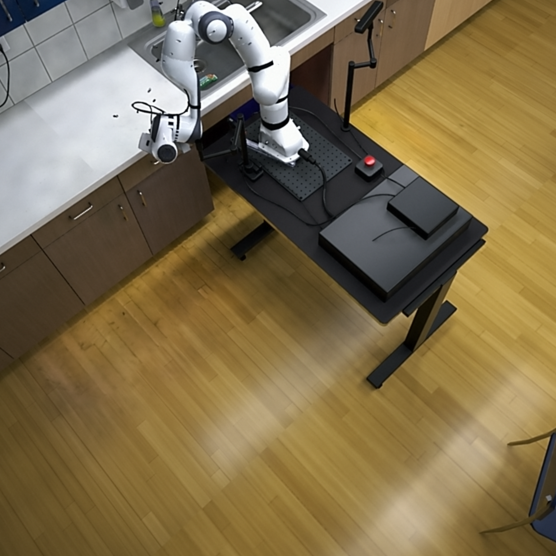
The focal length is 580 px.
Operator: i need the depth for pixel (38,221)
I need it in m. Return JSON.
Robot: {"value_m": 2.33}
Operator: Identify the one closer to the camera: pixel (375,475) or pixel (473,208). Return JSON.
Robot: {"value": "pixel (375,475)"}
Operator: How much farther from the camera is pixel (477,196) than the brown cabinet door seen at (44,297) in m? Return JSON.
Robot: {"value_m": 0.62}
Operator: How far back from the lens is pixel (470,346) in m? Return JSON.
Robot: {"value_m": 2.91}
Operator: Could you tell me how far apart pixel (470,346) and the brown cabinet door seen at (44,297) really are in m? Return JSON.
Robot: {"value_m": 2.08}
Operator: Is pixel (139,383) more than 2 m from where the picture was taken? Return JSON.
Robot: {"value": true}
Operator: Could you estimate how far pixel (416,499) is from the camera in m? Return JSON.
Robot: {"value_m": 2.58}
